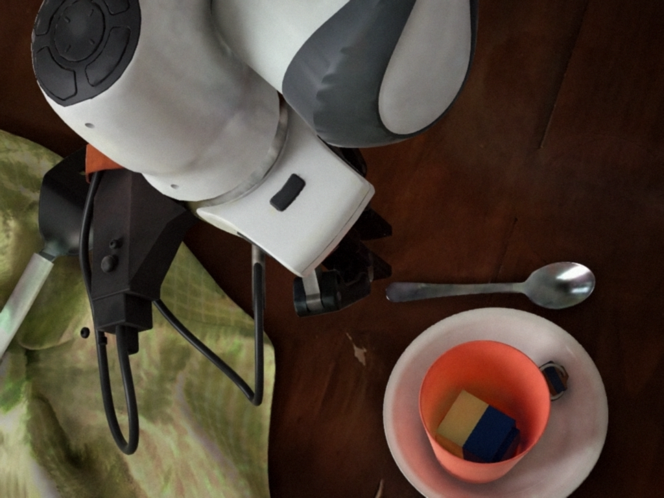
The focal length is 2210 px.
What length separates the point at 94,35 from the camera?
1.074 m

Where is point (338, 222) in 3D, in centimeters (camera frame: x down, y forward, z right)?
(-1.4, 116.9, 0.3)

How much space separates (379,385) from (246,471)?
0.337 ft

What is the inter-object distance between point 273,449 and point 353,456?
0.051 m

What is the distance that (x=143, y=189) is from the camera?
1248 mm

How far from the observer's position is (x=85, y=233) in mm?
1278

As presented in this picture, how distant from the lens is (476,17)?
1084 mm

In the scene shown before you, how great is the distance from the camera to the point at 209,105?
111.2 cm

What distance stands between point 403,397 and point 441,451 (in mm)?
79

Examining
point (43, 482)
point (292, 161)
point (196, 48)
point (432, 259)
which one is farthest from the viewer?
point (432, 259)

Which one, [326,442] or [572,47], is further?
[572,47]

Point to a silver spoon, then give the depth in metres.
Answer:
(556, 277), 1.423 metres

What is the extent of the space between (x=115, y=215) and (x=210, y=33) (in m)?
0.178

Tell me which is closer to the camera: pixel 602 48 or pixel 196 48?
pixel 196 48

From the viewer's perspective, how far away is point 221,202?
1.181 m

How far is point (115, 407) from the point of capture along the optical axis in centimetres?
138.1

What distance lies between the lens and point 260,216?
117.6cm

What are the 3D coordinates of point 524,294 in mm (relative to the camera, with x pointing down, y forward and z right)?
(29, 1421, 124)
